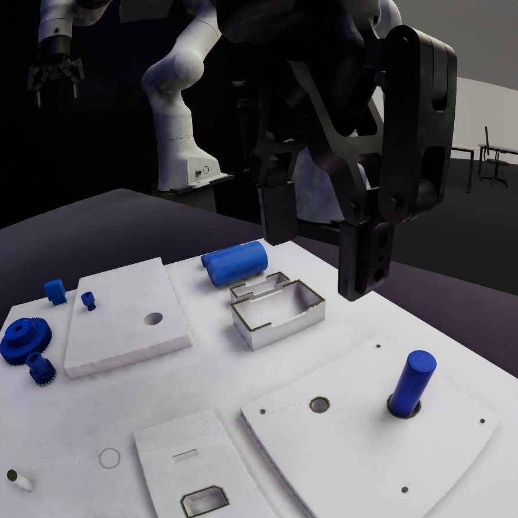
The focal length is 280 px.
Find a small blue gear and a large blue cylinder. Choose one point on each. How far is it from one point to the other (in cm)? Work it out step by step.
Small blue gear: at (41, 377), depth ≈ 13.6 cm
Large blue cylinder: at (248, 254), depth ≈ 27.4 cm
Offset in the image plane ≈ 17.5 cm
Depth offset = 27.4 - 13.6 = 13.8 cm
Total distance = √(offset in the image plane² + depth offset²) = √(17.5² + 13.8²) = 22.3 cm
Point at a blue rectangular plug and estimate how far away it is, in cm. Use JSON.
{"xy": [54, 291], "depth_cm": 22.8}
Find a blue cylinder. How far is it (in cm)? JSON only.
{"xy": [412, 390], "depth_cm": 11.0}
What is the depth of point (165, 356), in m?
0.183
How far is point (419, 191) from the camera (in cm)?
7.9
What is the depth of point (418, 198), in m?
0.078
